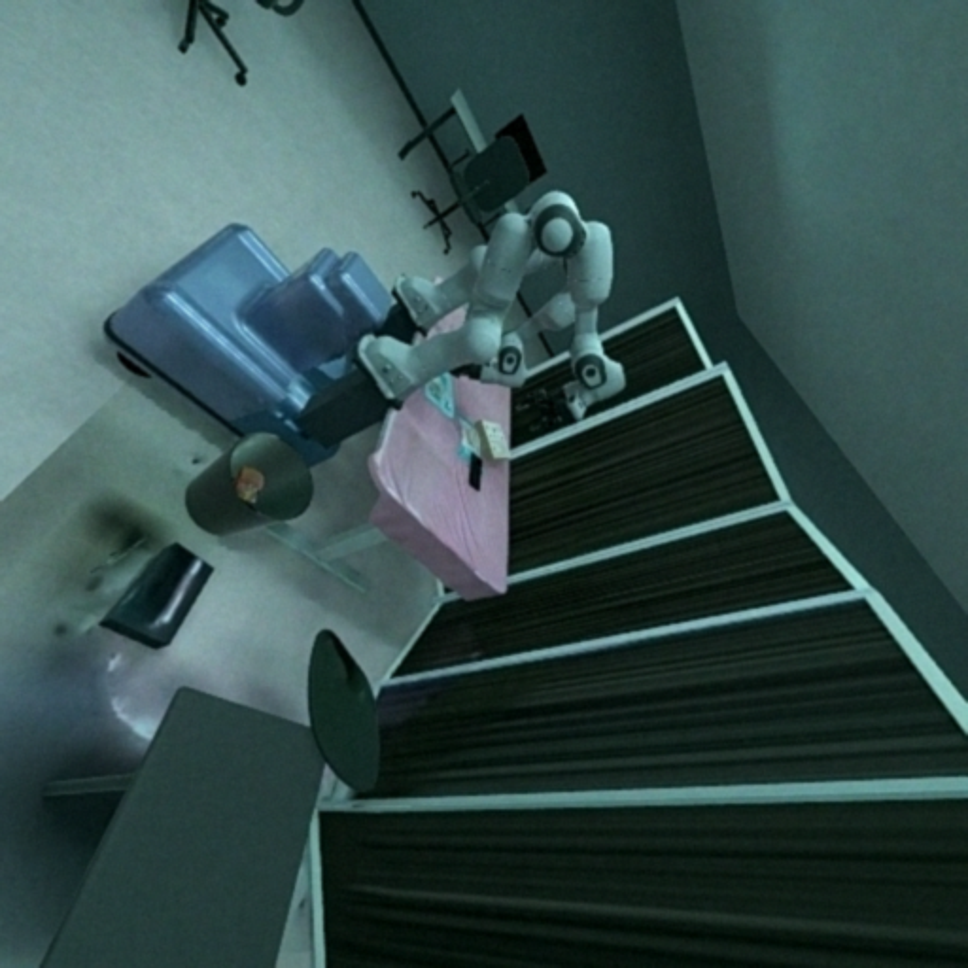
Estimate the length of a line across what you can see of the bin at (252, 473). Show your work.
Actual span ≈ 26.9 cm
Edge pixels: (219, 456), (277, 523)
Apparent span = √((277 - 219)² + (523 - 456)²) = 89 px
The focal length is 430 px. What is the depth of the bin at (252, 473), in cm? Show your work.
Depth = focal length × actual span / apparent span = 430 × 26.9 / 89 = 130.0 cm
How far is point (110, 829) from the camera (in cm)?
72.6
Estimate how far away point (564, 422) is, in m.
2.748
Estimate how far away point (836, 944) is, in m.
0.758
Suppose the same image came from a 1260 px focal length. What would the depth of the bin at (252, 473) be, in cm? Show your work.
Depth = focal length × actual span / apparent span = 1260 × 26.9 / 89 = 380.8 cm
